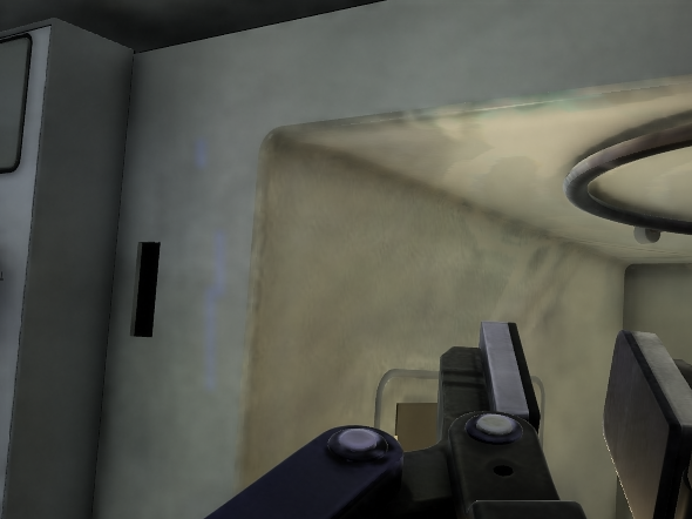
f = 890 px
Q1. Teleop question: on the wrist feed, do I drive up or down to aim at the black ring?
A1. Up.

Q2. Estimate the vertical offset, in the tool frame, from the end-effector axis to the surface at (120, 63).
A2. 1.7 inches up.

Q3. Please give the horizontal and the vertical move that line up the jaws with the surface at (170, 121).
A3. 3.8 inches left, then 1.2 inches up.

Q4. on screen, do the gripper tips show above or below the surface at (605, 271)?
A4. Below.

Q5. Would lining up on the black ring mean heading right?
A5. Yep.

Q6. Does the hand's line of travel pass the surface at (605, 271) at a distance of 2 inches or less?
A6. Nope.

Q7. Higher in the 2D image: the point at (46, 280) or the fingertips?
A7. The point at (46, 280).

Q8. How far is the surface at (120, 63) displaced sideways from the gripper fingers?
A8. 4.4 inches left.

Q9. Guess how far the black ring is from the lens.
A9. Approximately 8.5 inches.

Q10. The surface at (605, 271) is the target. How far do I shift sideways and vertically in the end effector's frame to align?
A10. 2.4 inches right, then 2.8 inches down.

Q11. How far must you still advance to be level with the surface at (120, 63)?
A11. Approximately 4.0 inches.

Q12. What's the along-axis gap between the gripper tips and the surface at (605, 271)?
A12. Approximately 9.9 inches.

